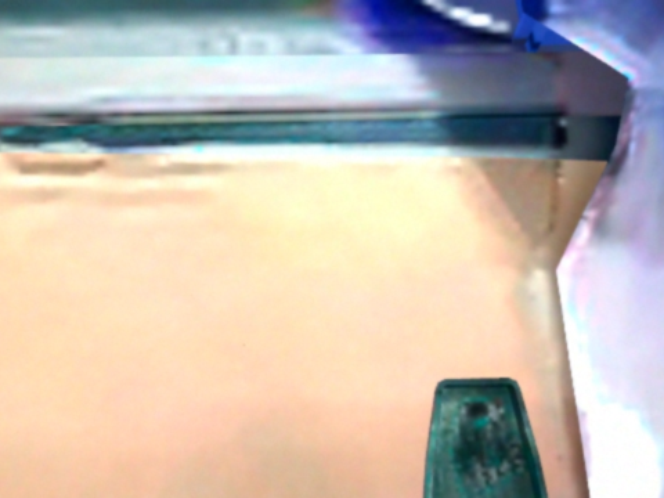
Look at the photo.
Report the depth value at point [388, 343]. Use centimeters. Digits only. 26
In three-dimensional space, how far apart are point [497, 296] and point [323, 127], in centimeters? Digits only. 10
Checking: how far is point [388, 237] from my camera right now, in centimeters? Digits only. 27
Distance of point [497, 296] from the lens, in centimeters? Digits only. 27
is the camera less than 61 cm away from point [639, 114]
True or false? true
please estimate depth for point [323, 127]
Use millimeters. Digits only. 290
